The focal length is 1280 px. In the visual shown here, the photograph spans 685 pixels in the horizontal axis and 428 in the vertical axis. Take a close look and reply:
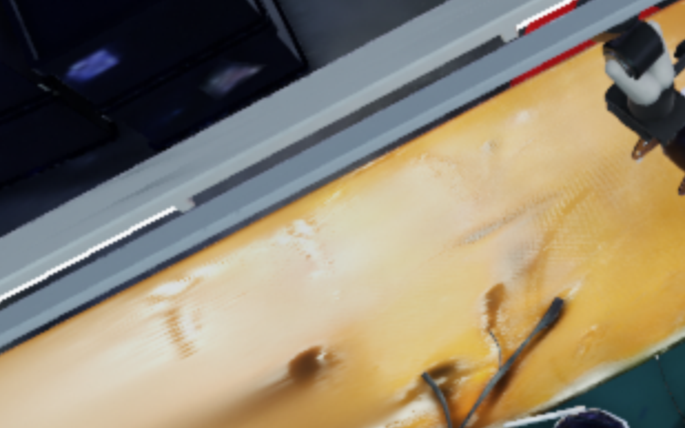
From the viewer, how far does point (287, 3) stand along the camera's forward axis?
2870 mm

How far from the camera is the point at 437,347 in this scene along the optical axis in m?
1.870

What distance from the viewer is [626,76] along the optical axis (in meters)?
1.463

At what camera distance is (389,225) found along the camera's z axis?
1932mm

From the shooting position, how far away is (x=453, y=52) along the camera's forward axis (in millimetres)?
1110

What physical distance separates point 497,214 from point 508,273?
0.093 m

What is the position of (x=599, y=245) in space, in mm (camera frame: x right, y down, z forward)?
(375, 45, 1840)

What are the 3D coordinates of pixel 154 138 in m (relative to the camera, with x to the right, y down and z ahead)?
(-0.402, -0.161, 2.812)

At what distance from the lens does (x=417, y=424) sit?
1.852 meters

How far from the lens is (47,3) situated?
2.394m

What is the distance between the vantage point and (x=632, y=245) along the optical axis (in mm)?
1827

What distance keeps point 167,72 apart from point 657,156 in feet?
3.571

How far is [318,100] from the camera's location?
111.8cm

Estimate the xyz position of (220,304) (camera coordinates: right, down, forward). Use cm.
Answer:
(-18.4, 13.9, 197.4)

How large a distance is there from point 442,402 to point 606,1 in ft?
3.322

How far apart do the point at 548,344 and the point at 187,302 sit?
1.840ft

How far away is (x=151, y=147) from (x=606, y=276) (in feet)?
4.296
